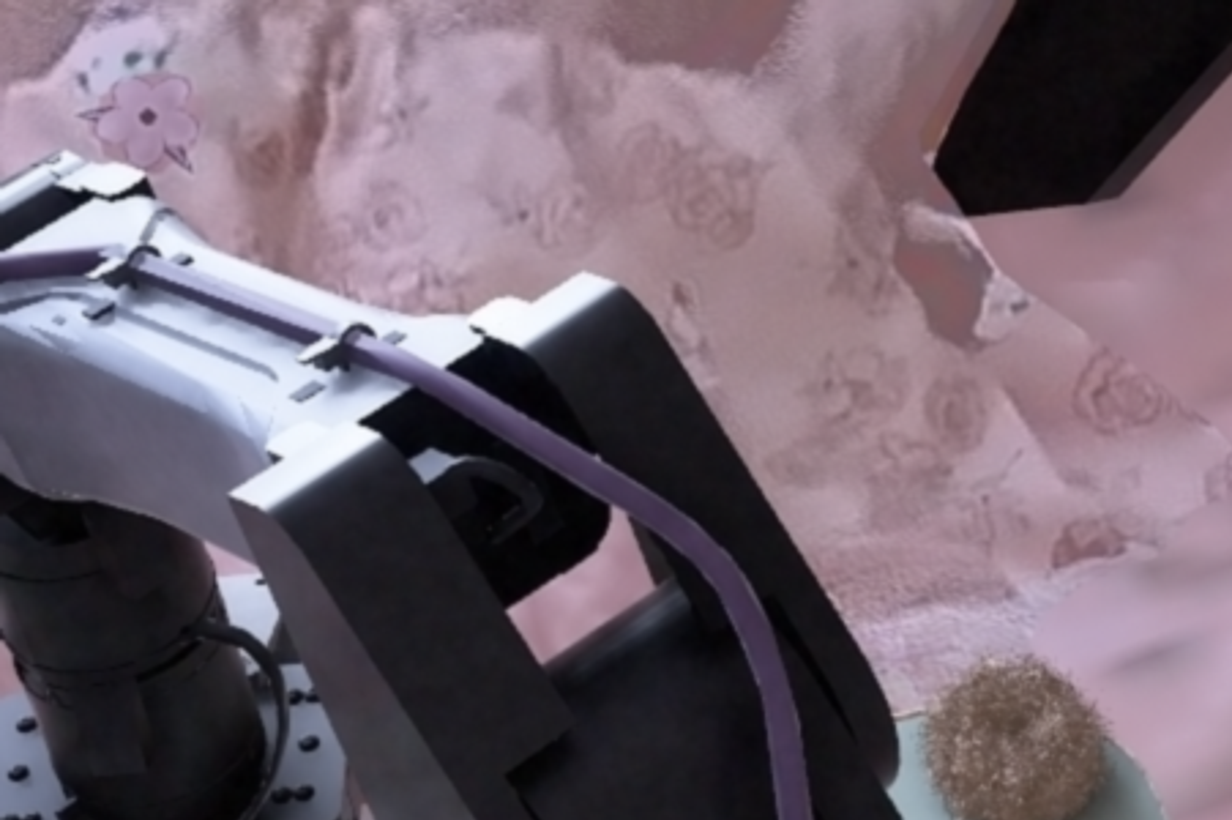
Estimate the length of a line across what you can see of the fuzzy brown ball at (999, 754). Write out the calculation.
Actual size: about 5.4 cm
Edges: (944, 792), (1086, 697)
Size in pixels = sqrt((1086 - 944)^2 + (792 - 697)^2) = 171 px
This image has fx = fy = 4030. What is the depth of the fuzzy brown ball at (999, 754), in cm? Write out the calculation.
Depth = focal length * actual size / size in pixels = 4030 * 5.4 / 171 = 127.3 cm
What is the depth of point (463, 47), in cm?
168.0
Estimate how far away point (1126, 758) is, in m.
1.289
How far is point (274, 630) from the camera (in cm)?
112.7
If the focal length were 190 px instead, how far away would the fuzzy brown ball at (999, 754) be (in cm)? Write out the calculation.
Depth = focal length * actual size / size in pixels = 190 * 5.4 / 171 = 6.0 cm
